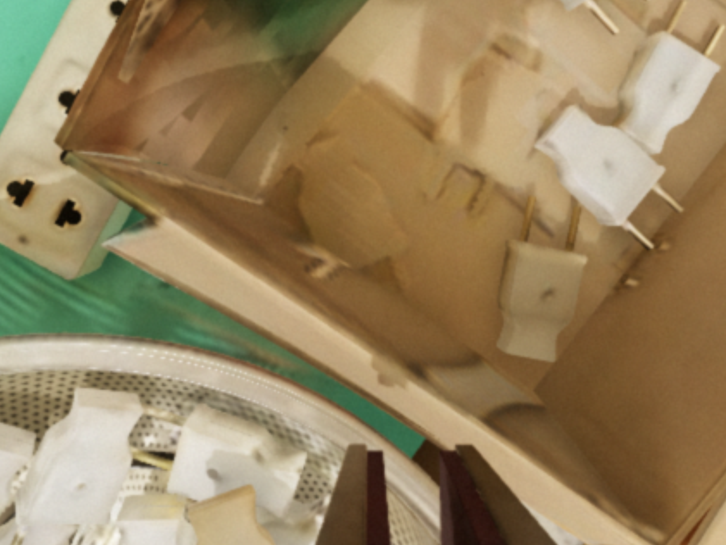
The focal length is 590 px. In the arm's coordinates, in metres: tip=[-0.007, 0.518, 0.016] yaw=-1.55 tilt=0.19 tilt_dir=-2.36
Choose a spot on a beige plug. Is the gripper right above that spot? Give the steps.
Beige plug: pixel (547, 300)
Going straight down, the gripper lands at: (360, 383)
Error right in the image ~ 0.073 m
Error up in the image ~ 0.019 m
Image right, in the arm's axes = (cos(yaw), sin(yaw)) = (cos(-1.55), sin(-1.55)) = (0.021, -1.000)
Image up, in the arm's axes = (-sin(yaw), cos(yaw)) = (1.000, 0.021)
Move = error right * image right + error up * image up = 0.073 * (0.021, -1.000) + 0.019 * (1.000, 0.021) = (0.021, -0.073) m
New position = tip + move = (-0.007, 0.518) + (0.021, -0.073) = (0.014, 0.445) m
Distance to move = sqrt(0.021**2 + (-0.073)**2) = 0.076 m
Lined up (within 0.02 m)? 0.076 >= 0.02, so no
